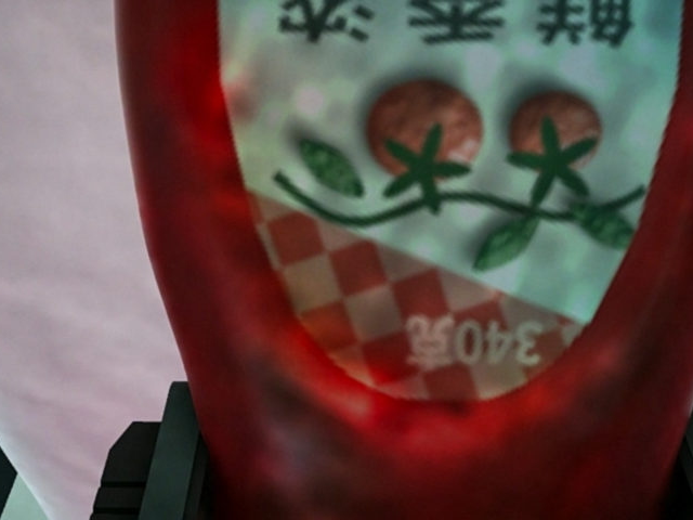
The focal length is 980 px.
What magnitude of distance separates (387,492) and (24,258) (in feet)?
0.57

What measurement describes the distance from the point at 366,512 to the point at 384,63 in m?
0.05

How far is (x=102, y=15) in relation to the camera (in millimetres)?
208

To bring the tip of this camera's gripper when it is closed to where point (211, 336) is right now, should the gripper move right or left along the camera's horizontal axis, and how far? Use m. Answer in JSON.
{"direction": "left", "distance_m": 0.028}

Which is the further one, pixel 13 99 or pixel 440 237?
pixel 13 99

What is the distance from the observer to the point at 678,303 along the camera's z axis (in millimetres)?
108

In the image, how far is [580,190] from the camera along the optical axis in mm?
105

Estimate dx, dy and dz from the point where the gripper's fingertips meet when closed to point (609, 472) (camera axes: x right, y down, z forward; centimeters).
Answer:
(1.8, -0.1, -2.6)

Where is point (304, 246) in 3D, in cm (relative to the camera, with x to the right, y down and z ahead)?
(-0.5, -0.1, 10.8)

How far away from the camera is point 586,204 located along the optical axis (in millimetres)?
106

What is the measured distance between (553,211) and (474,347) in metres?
0.02

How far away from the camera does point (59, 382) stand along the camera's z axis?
0.954 ft

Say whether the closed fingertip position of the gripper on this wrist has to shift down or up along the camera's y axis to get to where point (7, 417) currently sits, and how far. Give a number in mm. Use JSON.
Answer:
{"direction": "down", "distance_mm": 23}

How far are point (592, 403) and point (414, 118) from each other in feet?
0.12

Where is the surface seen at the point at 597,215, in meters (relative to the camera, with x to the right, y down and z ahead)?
(0.027, -0.005, 0.106)

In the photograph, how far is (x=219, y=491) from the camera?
12.2 centimetres

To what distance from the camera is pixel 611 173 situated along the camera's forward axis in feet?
0.35

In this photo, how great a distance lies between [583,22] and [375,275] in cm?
3.5

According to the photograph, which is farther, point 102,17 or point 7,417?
point 7,417

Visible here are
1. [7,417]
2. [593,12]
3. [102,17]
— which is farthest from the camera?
[7,417]

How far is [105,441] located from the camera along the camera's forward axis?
309 millimetres

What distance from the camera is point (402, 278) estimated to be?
10.8cm

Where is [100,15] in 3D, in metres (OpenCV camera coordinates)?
(-0.052, -0.051, 0.208)

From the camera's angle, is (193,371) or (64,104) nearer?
(193,371)

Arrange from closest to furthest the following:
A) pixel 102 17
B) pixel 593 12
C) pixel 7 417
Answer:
pixel 593 12 < pixel 102 17 < pixel 7 417

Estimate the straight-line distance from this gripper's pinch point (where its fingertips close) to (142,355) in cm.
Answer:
16.2
